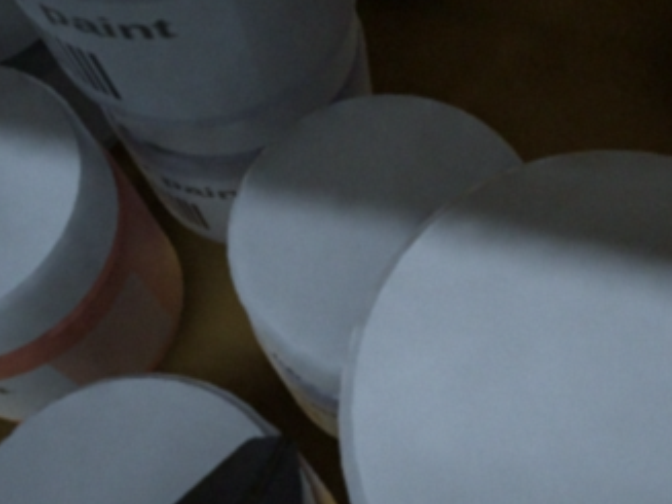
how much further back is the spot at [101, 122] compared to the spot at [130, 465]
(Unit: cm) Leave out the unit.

7.1

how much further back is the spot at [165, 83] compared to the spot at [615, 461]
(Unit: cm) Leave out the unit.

6.4

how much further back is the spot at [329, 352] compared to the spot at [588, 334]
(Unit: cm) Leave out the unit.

5.7

